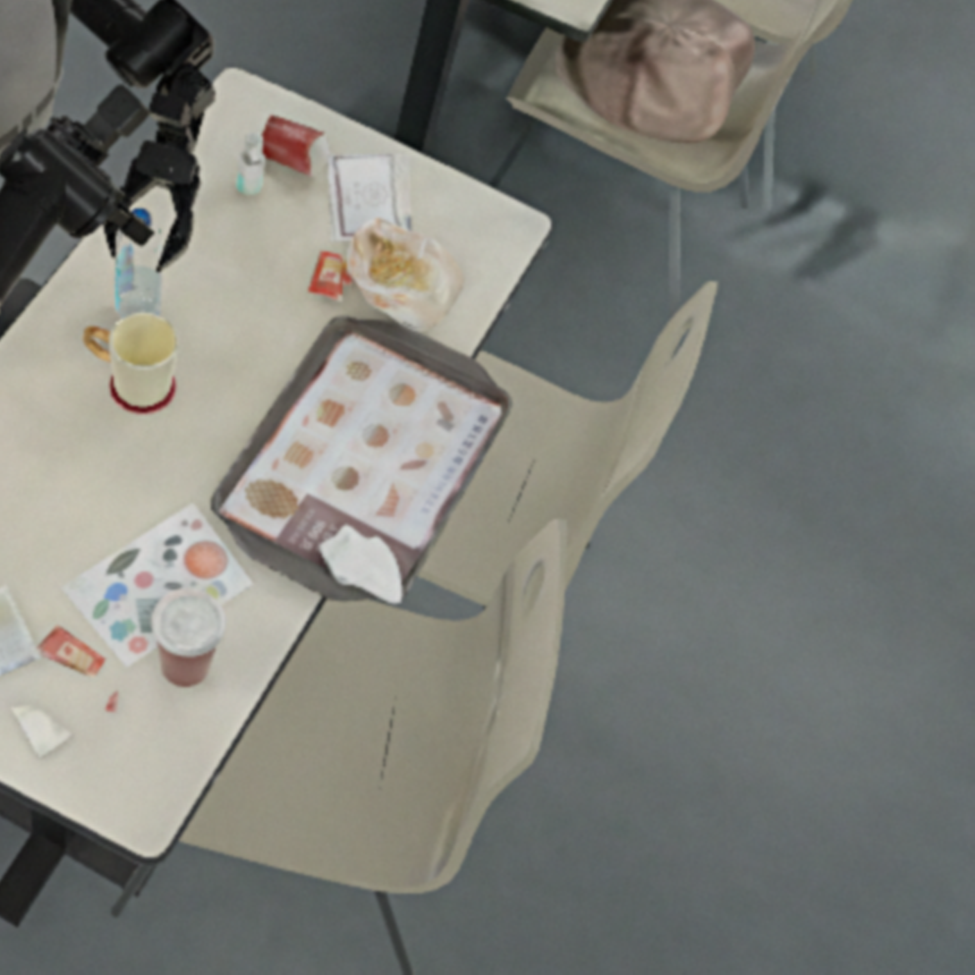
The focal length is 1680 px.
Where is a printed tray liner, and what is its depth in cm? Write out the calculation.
Pixel: (379, 452)
Endpoints: (285, 416), (446, 508)
Size in pixels = √((446 − 285)² + (508 − 416)²) = 185 px
True size ≈ 25.8 cm
Distance = focal length × true size / size in pixels = 1680 × 25.8 / 185 = 234.3 cm
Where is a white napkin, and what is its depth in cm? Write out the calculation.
Pixel: (375, 558)
Endpoints: (319, 544), (400, 576)
Size in pixels = √((400 − 319)² + (576 − 544)²) = 87 px
True size ≈ 11.6 cm
Distance = focal length × true size / size in pixels = 1680 × 11.6 / 87 = 224.0 cm
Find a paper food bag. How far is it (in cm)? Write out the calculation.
Pixel: (427, 295)
Endpoints: (351, 239), (453, 304)
Size in pixels = √((453 − 351)² + (304 − 239)²) = 121 px
True size ≈ 17.9 cm
Distance = focal length × true size / size in pixels = 1680 × 17.9 / 121 = 248.5 cm
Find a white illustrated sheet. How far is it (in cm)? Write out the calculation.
Pixel: (168, 563)
Endpoints: (93, 627), (222, 543)
Size in pixels = √((222 − 93)² + (627 − 543)²) = 154 px
True size ≈ 20.8 cm
Distance = focal length × true size / size in pixels = 1680 × 20.8 / 154 = 226.9 cm
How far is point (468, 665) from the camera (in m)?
2.47
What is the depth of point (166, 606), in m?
2.04
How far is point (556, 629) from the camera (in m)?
2.09
